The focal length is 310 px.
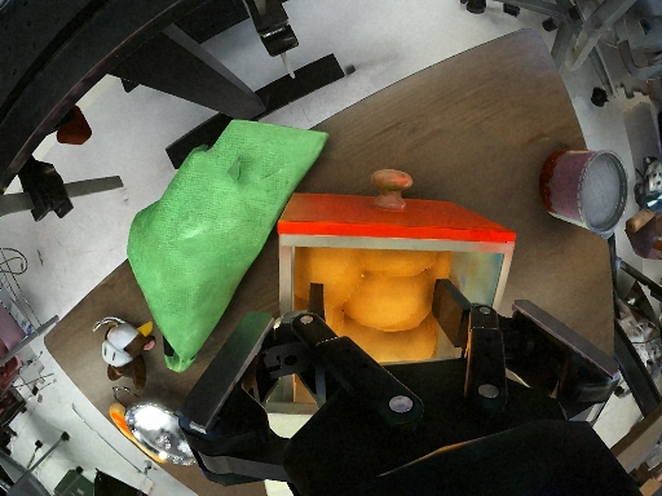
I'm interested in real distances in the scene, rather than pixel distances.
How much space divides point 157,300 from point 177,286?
0.077 ft

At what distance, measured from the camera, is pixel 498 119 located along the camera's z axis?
20.9 cm

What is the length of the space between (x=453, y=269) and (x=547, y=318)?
96 mm

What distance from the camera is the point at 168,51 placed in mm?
272

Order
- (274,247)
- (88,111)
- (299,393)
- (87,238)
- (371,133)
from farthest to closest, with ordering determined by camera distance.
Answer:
1. (87,238)
2. (88,111)
3. (274,247)
4. (371,133)
5. (299,393)

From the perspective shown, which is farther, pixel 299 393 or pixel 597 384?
pixel 299 393

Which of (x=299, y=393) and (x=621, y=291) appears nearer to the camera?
(x=299, y=393)

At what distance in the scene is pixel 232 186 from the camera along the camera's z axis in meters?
0.20

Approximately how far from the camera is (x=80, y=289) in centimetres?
100.9

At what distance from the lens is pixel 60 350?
26.3cm

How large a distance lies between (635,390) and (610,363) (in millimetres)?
398

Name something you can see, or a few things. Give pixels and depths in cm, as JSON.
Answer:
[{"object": "wooden box", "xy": [330, 225], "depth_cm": 13.1}, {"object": "green cloth", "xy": [182, 265], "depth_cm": 20.6}, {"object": "silver metal pot", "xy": [162, 397], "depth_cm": 26.2}]

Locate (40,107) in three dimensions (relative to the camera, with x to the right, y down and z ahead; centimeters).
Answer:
(-19.8, -9.6, 13.3)

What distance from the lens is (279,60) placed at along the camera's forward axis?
80.5cm

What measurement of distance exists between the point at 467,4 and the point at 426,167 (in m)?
0.94

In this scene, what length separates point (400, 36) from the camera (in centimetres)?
78.6

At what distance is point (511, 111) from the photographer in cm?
20.6

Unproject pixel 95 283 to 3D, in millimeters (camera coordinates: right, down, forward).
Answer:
(-942, 142, 1001)
